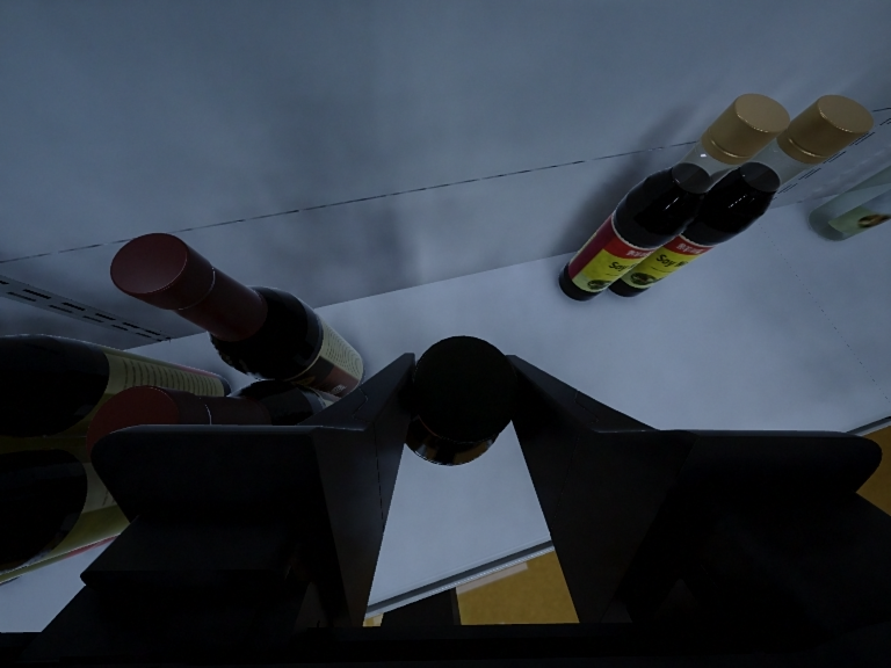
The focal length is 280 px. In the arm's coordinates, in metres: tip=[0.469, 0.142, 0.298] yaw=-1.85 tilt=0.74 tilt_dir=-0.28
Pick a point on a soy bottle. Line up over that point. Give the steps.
Soy bottle: pixel (614, 241)
Spot straight below the gripper: (439, 405)
Error right in the picture ≈ 0.176 m
Error up in the picture ≈ 0.161 m
Picture right, in the arm's axes = (cos(yaw), sin(yaw)) = (cos(-1.85), sin(-1.85)) = (-0.276, -0.961)
Picture up, in the arm's axes = (-sin(yaw), cos(yaw)) = (0.961, -0.276)
Move = error right × picture right + error up × picture up = 0.176 × (-0.276, -0.961) + 0.161 × (0.961, -0.276) = (0.106, -0.214) m
New position = tip + move = (0.469, 0.142) + (0.106, -0.214) = (0.575, -0.072) m
Distance to move = √(0.106² + (-0.214)²) = 0.239 m
Lined up to begin with (within 0.02 m)? 0.239 ≥ 0.02, so no
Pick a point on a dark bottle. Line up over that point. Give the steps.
Dark bottle: pixel (262, 322)
Spot straight below the gripper: (439, 405)
Error right in the picture ≈ -0.116 m
Error up in the picture ≈ 0.037 m
Picture right, in the arm's axes = (cos(yaw), sin(yaw)) = (cos(-1.85), sin(-1.85)) = (-0.276, -0.961)
Picture up, in the arm's axes = (-sin(yaw), cos(yaw)) = (0.961, -0.276)
Move = error right × picture right + error up × picture up = -0.116 × (-0.276, -0.961) + 0.037 × (0.961, -0.276) = (0.068, 0.101) m
New position = tip + move = (0.469, 0.142) + (0.068, 0.101) = (0.537, 0.243) m
Distance to move = √(0.068² + 0.101²) = 0.122 m
Lined up to begin with (within 0.02 m)? 0.122 ≥ 0.02, so no
